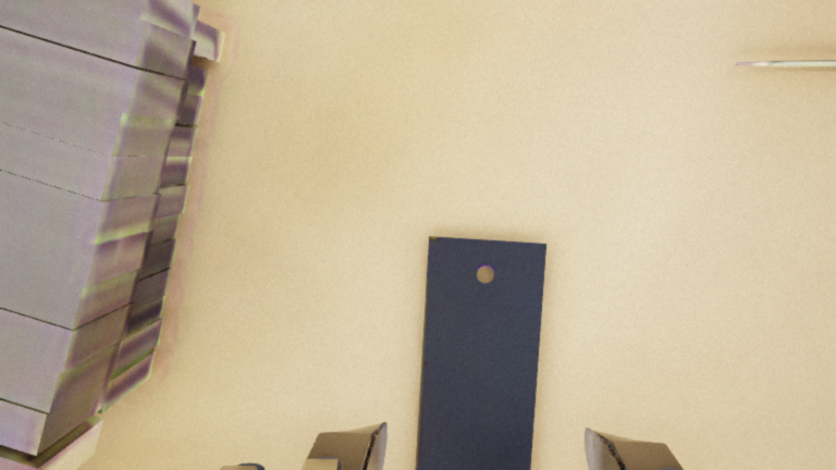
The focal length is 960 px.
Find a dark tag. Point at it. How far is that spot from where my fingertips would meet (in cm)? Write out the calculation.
Where the fingertips would meet: pixel (485, 436), depth ≈ 23.0 cm
Dark tag: pixel (501, 319), depth ≈ 25.5 cm
Forward = object depth - fingertip depth = 25.5 - 23.0 = 2.5 cm
Right of the fingertips ≈ 0.6 cm
Down from the fingertips ≈ -2.6 cm
Total distance = √(forward² + right² + down²) = √(2.5² + 0.6² + (-2.6)²) = 3.7 cm
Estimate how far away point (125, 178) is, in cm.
19.8
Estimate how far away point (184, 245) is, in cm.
26.0
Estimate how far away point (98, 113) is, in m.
0.19
